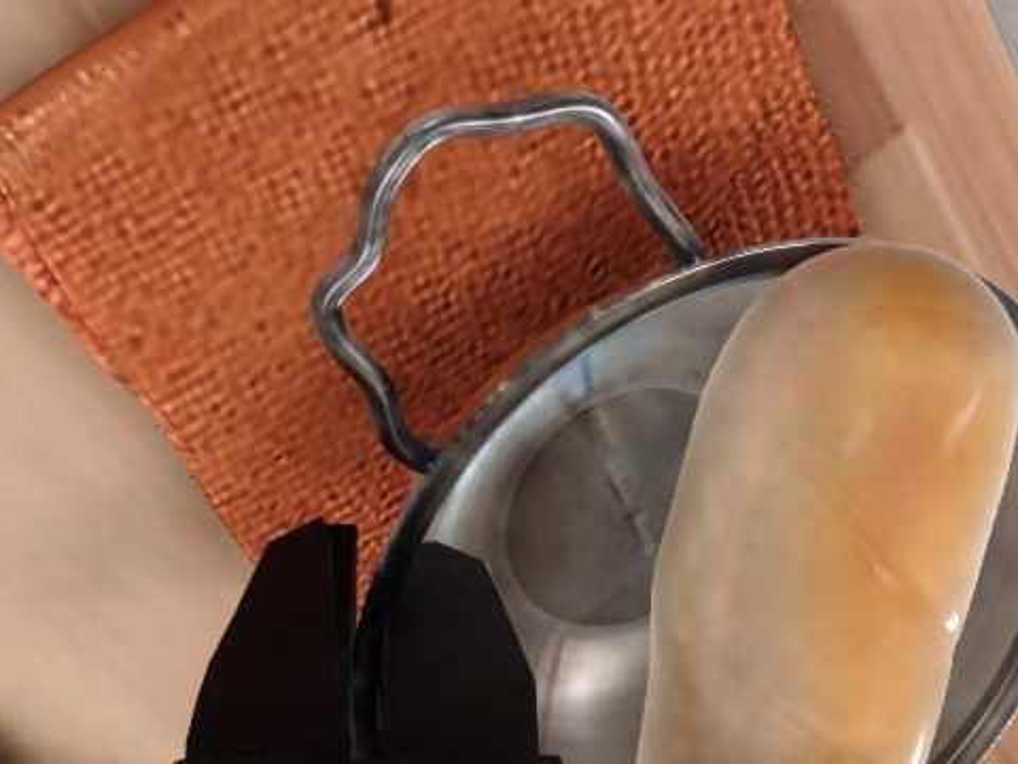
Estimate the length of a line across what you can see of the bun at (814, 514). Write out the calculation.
Real size ≈ 3.0 cm
Edge pixels: (679, 478), (981, 560)
Apparent size = sqrt((981 - 679)^2 + (560 - 478)^2) = 313 px
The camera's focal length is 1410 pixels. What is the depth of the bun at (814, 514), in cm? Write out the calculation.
Distance from the camera = focal length * real size / apparent size = 1410 * 3.0 / 313 = 13.5 cm
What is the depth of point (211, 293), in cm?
18.4
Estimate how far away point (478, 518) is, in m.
0.182
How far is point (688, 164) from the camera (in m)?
0.200
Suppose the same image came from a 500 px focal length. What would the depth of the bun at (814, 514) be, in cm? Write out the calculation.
Distance from the camera = focal length * real size / apparent size = 500 * 3.0 / 313 = 4.8 cm
